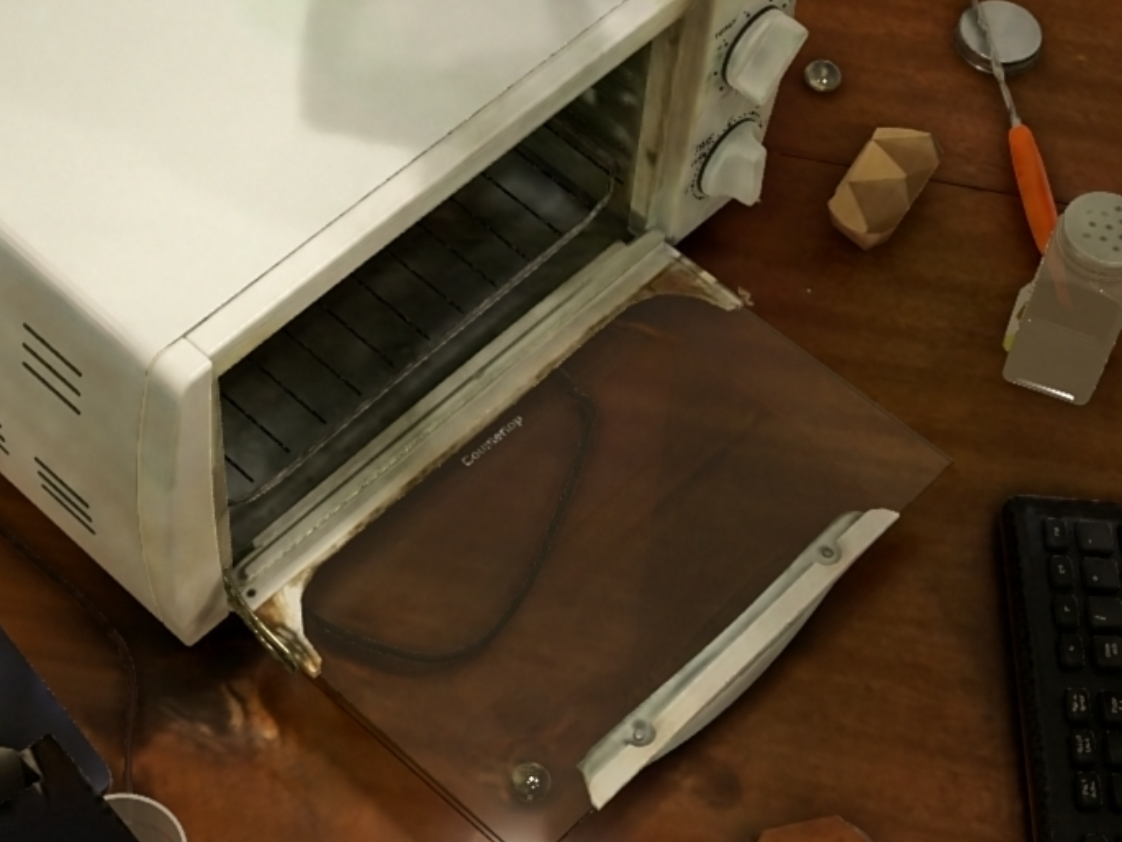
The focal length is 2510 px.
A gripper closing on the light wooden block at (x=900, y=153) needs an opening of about 3.4cm.
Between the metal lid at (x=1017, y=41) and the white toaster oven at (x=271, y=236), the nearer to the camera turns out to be the white toaster oven.
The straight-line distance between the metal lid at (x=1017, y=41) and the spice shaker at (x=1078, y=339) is 21.4cm.
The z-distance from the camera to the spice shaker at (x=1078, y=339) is 112.4cm.
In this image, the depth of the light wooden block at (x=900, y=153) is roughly 120.8cm.
